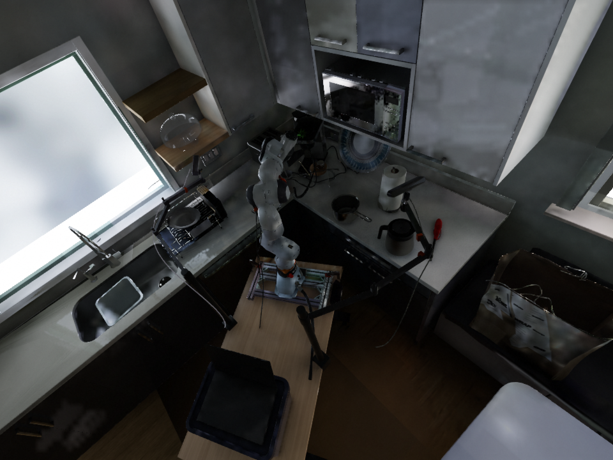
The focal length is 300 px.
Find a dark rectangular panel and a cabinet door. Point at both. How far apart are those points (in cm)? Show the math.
Dark rectangular panel: at (242, 383), depth ≈ 140.3 cm
Cabinet door: at (239, 97), depth ≈ 189.7 cm
Difference in the image plane ≈ 154.2 cm
Depth difference = 189.7 - 140.3 = 49.4 cm
Distance = sqrt(difference in the image plane^2 + depth difference^2) = sqrt(154.2^2 + 49.4^2) = 161.9 cm
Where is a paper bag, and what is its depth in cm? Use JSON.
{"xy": [542, 317], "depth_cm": 130.4}
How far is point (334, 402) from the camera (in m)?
2.133
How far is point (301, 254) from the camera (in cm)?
273.6
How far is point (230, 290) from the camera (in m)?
2.339
